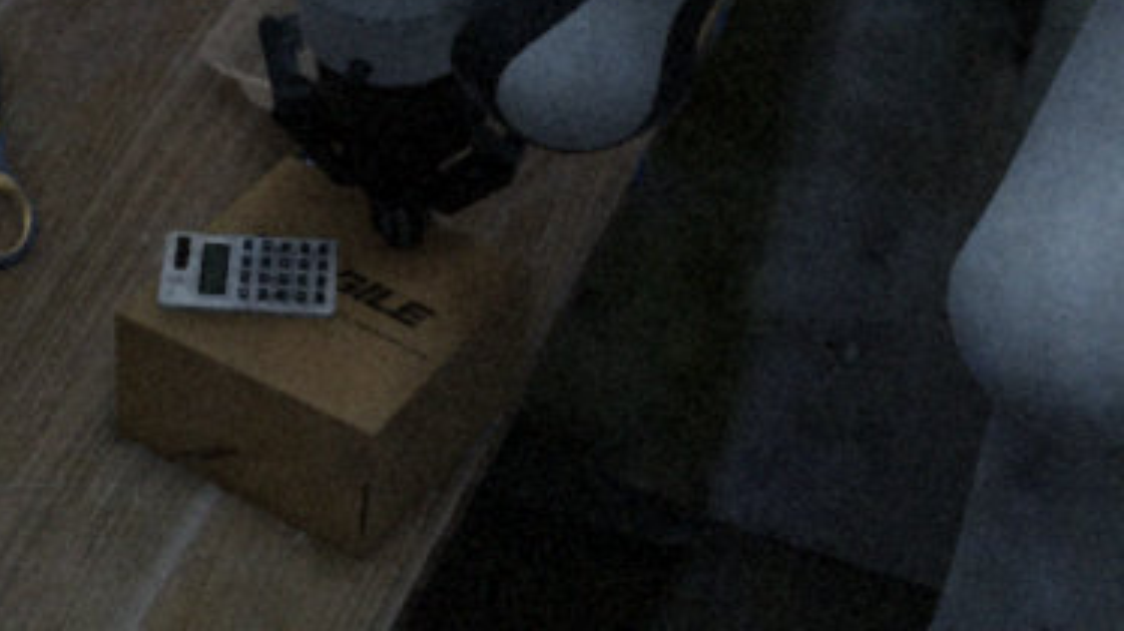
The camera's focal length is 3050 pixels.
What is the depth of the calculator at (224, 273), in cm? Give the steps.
Actual size ~ 8.5 cm
Endpoints: (162, 270), (336, 280)
Size in pixels = sqrt((336 - 162)**2 + (280 - 270)**2) = 174 px
Distance from the camera = focal length * actual size / size in pixels = 3050 * 8.5 / 174 = 149.0 cm
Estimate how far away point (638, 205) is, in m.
2.58
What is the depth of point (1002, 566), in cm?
126.3
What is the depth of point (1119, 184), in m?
1.09
